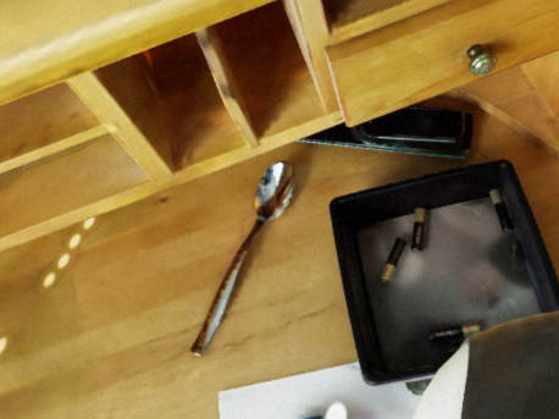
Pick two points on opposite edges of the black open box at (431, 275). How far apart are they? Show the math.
Actual size ≈ 17.3 cm
Edge pixels: (344, 297), (546, 246)
Apparent size = √((546 − 344)² + (297 − 246)²) = 208 px
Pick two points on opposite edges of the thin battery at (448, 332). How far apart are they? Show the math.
Actual size ≈ 4.4 cm
Edge pixels: (429, 336), (480, 328)
Apparent size = √((480 − 429)² + (336 − 328)²) = 52 px
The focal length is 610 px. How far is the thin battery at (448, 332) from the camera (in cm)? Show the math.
Distance = focal length × actual size ÷ apparent size = 610 × 4.4 ÷ 52 = 51.6 cm
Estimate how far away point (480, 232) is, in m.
0.57
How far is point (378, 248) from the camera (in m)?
0.58
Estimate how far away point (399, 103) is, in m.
0.47
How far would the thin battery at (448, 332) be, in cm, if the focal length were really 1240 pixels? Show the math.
Distance = focal length × actual size ÷ apparent size = 1240 × 4.4 ÷ 52 = 104.9 cm
